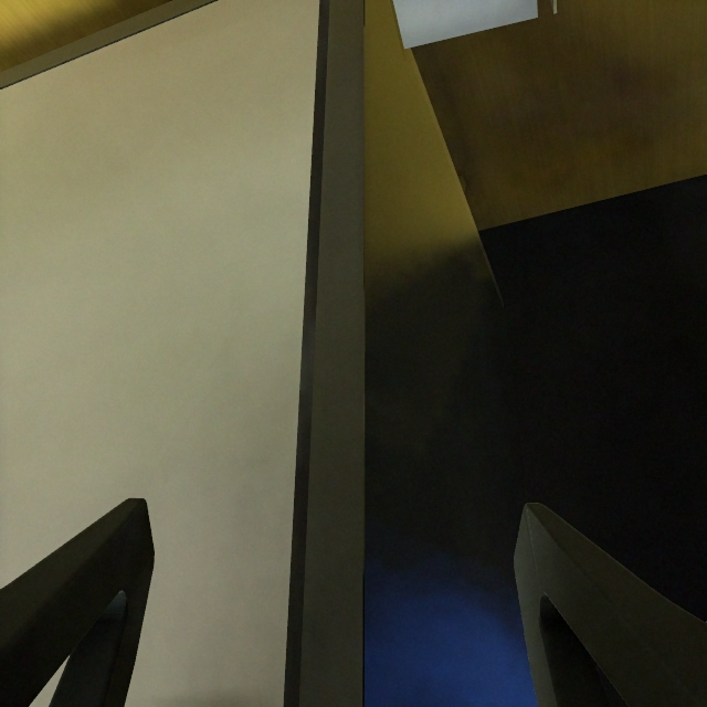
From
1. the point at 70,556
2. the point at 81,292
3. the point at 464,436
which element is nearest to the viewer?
the point at 70,556

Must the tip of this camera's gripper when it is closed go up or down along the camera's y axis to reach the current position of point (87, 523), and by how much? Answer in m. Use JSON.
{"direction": "down", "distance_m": 0.020}

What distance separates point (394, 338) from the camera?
0.733 feet

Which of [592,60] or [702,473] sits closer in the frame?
[592,60]

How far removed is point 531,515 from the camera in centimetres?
10.8

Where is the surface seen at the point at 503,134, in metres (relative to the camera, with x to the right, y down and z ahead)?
(0.125, -0.183, 0.562)

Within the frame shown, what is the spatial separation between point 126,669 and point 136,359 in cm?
13.5

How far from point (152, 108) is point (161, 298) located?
11.0 centimetres

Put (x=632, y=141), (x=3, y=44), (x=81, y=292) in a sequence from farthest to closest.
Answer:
(x=632, y=141)
(x=3, y=44)
(x=81, y=292)

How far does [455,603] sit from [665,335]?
48.0cm

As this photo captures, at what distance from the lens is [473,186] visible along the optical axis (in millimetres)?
614

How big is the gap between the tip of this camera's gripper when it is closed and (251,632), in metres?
0.065

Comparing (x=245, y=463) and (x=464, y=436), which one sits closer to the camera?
(x=245, y=463)

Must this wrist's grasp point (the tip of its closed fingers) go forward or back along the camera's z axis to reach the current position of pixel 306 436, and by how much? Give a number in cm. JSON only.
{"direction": "forward", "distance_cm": 7.6}

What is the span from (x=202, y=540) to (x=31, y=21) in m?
0.453

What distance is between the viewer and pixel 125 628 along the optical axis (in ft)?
0.331

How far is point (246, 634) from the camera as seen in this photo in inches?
6.42

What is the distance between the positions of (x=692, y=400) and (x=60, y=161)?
0.546 metres

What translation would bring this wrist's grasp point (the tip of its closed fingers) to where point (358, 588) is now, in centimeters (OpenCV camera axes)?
(0.4, 2.5, 4.4)

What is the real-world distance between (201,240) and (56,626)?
179 millimetres

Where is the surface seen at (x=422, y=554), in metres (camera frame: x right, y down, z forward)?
(0.021, 0.062, 0.208)

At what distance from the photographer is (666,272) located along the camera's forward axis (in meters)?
0.647

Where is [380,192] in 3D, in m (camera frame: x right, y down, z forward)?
(0.010, -0.058, 0.241)

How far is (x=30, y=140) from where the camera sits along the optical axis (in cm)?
32.4

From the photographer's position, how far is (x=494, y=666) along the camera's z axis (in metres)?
0.273

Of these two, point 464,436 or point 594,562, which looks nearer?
point 594,562

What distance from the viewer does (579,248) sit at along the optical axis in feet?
2.318
